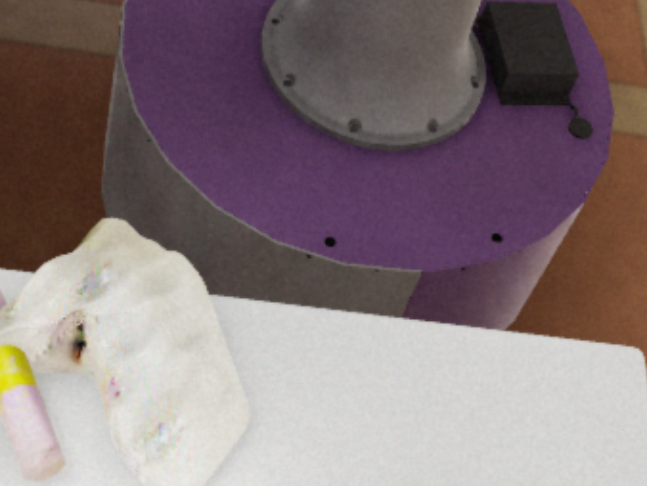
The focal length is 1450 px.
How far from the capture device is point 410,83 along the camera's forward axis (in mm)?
1498

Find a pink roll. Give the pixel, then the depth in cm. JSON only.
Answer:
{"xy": [41, 465], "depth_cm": 101.4}

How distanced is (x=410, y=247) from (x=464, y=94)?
0.21 meters

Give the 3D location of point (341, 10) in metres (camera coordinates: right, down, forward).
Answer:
(0.018, -0.234, 1.449)

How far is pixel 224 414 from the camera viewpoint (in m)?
1.07

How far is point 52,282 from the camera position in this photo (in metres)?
1.07

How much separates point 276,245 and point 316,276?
5.6 cm

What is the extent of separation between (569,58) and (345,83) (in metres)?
0.27

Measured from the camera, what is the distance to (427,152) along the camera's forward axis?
1.54 metres

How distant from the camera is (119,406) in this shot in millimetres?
1045

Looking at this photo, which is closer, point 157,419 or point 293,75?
point 157,419

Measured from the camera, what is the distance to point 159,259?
111.2 centimetres

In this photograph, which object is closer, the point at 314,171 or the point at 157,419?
the point at 157,419

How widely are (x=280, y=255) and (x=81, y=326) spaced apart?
414 mm

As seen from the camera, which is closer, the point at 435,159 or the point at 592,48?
the point at 435,159

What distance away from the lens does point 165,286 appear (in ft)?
3.66

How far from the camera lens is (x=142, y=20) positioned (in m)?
1.56

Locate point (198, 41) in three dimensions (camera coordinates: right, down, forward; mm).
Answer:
(-135, -218, 1560)
